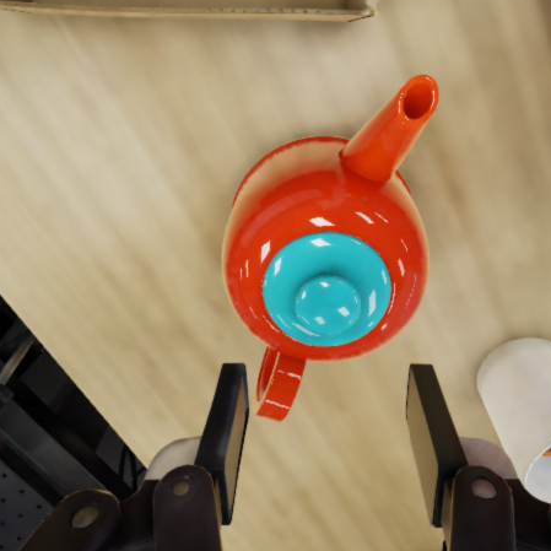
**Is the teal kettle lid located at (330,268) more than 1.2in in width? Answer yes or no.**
yes

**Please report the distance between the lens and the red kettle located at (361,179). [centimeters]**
~19.1cm

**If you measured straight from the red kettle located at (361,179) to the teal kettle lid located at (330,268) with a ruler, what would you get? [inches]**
~1.6in

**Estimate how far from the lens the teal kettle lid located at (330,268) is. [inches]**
~7.3in

